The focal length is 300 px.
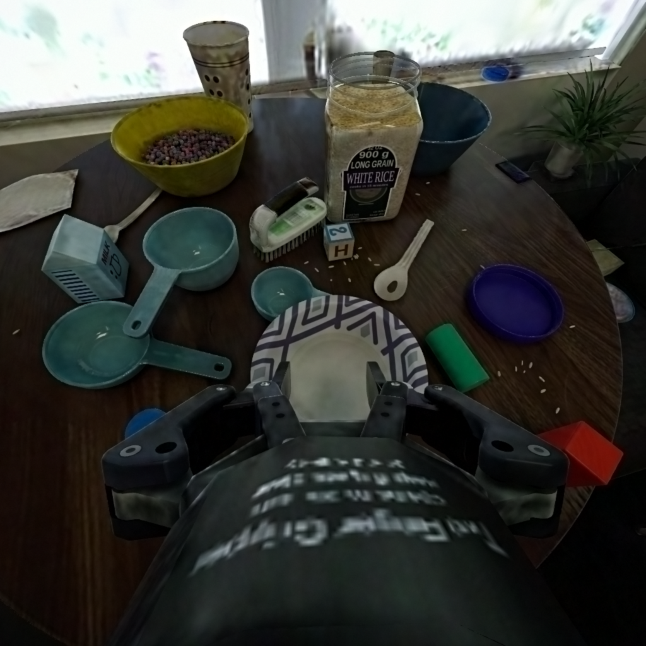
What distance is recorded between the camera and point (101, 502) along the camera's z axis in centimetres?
23.8

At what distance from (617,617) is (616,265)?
3.955 ft

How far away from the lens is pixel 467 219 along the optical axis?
0.411 m

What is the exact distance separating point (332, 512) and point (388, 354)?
26.0 cm

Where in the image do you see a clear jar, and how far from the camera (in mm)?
[366, 144], 308 mm

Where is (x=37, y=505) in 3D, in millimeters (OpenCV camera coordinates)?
(-223, 142, 236)

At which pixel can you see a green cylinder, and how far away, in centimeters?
(454, 364), 27.4 centimeters

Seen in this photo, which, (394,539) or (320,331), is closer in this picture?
(394,539)

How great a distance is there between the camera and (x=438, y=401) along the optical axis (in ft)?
0.425

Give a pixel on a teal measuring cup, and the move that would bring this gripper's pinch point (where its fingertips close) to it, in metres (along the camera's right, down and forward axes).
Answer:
[185, 241], offset (-0.164, -0.127, 0.162)

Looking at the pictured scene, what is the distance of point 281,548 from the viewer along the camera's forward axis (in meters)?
0.035

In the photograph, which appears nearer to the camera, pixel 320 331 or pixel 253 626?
pixel 253 626

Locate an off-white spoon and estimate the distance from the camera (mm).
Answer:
(410, 253), 373 mm

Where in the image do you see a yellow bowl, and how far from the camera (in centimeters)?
(204, 178), 38.6 centimeters

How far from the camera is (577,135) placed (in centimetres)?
106.8

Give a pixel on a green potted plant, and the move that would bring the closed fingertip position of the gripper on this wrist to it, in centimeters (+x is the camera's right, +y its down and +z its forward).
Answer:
(565, 157), offset (87.7, -63.4, 90.9)

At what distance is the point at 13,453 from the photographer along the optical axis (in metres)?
0.255

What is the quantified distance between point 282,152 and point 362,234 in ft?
0.717

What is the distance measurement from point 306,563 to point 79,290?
1.250 feet

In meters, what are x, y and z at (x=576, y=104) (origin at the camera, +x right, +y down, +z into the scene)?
(0.874, -0.752, 1.042)

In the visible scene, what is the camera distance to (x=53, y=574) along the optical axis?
0.706ft

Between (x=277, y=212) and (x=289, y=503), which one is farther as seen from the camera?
(x=277, y=212)

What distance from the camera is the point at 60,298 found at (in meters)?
0.336
